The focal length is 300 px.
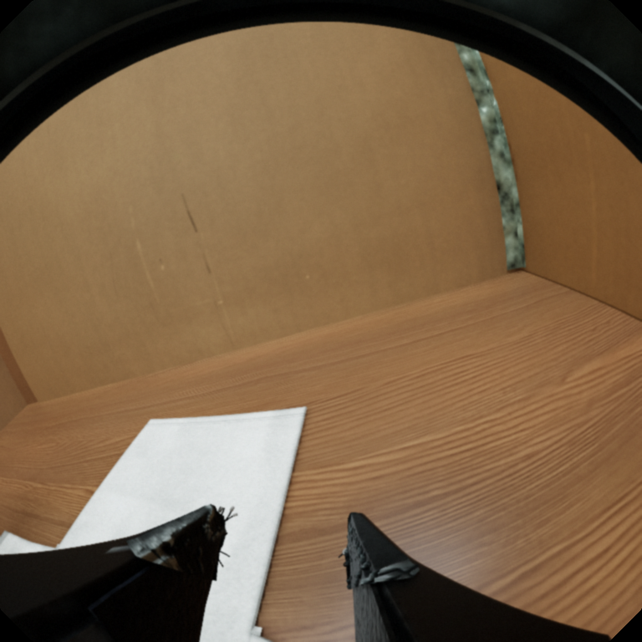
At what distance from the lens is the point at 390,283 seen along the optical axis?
0.597 meters

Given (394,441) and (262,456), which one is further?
(262,456)

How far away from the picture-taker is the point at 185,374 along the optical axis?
579mm

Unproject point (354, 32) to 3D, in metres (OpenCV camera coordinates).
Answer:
(0.067, -0.589, 0.399)

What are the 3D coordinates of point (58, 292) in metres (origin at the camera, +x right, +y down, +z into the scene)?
(-0.665, -0.073, 0.542)

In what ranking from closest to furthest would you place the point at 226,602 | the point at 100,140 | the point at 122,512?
the point at 226,602, the point at 122,512, the point at 100,140

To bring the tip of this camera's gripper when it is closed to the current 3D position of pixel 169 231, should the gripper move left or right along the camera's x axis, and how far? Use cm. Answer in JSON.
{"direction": "left", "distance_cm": 29.4}

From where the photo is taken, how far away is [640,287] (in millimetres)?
264

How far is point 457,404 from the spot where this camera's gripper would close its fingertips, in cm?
28.2

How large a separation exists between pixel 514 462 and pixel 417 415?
12.4cm

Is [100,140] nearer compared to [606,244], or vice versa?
[606,244]

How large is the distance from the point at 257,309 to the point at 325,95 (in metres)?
0.453

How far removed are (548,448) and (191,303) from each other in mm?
634

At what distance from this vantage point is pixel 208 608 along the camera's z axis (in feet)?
0.461

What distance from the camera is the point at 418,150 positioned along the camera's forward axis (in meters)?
0.501

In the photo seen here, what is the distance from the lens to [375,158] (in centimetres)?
50.6

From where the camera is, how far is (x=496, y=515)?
0.168m

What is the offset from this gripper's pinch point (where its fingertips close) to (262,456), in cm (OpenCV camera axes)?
(-5.5, 8.8, 23.0)

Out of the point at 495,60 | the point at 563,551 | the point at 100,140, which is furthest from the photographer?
the point at 100,140

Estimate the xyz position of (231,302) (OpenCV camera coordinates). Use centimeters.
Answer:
(-18.4, -3.8, 58.8)

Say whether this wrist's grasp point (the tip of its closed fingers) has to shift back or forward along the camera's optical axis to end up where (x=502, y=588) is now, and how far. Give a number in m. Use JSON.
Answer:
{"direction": "forward", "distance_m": 0.038}

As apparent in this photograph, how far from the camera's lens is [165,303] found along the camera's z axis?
578 mm

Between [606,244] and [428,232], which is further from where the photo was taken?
[428,232]

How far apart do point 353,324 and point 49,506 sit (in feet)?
2.098

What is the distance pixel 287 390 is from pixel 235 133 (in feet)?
1.557

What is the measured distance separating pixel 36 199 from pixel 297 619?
3.018 feet

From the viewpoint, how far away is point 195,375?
0.558 m
